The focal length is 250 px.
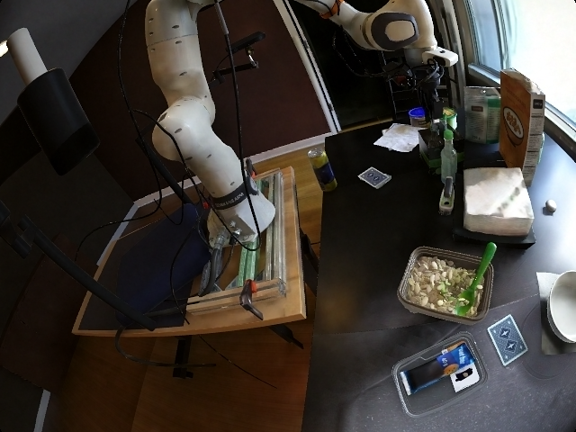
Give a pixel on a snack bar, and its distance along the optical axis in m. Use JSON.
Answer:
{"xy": [425, 372], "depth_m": 0.328}

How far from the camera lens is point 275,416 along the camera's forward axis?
3.115ft

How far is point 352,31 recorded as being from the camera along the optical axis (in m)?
0.46

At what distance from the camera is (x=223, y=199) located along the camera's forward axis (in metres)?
0.59

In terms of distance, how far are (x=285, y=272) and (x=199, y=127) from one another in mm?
381

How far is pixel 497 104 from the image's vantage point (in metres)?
0.53

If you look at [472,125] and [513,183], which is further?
[472,125]

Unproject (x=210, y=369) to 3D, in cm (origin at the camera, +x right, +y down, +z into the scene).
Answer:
(-48.0, 94.7, 127.0)

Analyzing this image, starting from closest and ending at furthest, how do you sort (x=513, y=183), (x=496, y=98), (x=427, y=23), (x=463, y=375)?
(x=463, y=375) < (x=427, y=23) < (x=513, y=183) < (x=496, y=98)

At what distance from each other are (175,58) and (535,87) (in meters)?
0.78

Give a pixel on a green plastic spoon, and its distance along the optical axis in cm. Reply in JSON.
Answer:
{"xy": [471, 293], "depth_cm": 35.6}

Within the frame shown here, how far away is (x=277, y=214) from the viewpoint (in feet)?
2.29

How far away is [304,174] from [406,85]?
1912mm

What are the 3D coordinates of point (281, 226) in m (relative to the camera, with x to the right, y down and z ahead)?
(-0.019, 0.028, 0.678)

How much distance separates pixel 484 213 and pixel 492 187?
0.09 meters

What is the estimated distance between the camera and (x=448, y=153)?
54.8cm

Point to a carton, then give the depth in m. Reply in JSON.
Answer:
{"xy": [524, 147], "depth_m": 0.410}

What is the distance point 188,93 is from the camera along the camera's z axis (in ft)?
1.55

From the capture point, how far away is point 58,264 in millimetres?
394

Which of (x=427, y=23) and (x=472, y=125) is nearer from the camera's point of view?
(x=427, y=23)
